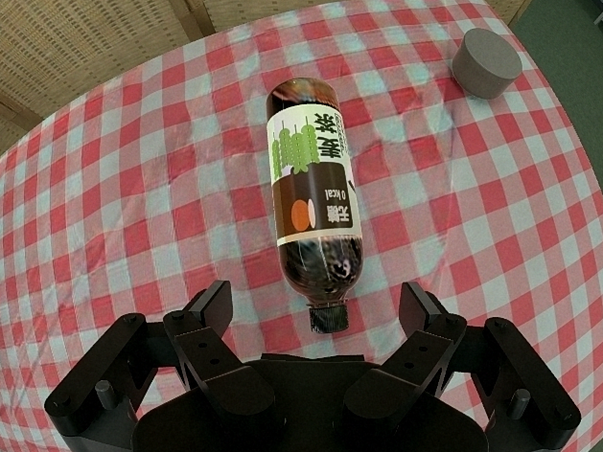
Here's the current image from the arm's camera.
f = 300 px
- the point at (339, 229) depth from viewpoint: 20.2 cm
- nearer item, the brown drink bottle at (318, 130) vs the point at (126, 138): The brown drink bottle at (318, 130)
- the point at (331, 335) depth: 25.0 cm
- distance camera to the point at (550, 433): 4.0 cm
